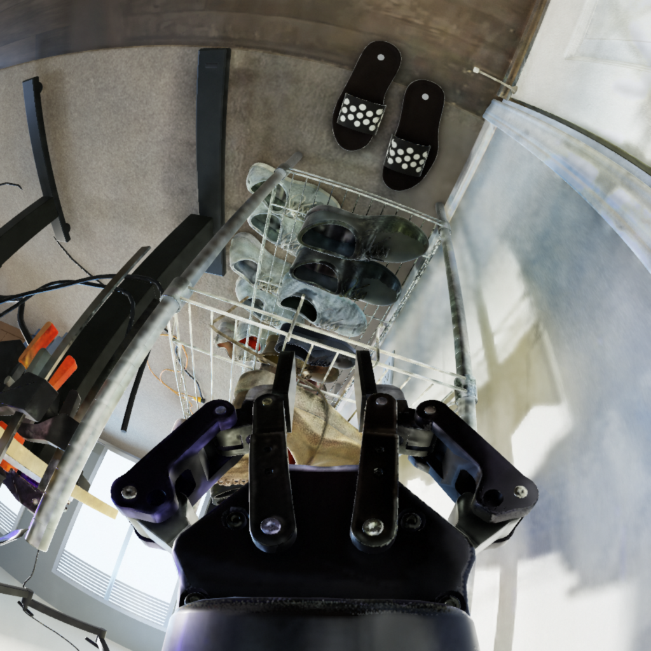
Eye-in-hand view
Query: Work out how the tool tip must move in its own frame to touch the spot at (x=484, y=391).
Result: right by 215 mm, down by 160 mm and forward by 179 mm
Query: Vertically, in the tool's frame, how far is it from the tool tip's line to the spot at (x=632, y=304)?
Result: up by 28 mm
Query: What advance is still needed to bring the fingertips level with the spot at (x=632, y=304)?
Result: 34 mm
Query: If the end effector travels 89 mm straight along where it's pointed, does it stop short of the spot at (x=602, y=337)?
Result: nope
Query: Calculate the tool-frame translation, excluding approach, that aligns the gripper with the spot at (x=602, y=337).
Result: right by 246 mm and down by 11 mm
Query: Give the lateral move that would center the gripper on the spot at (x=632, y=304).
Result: right by 256 mm
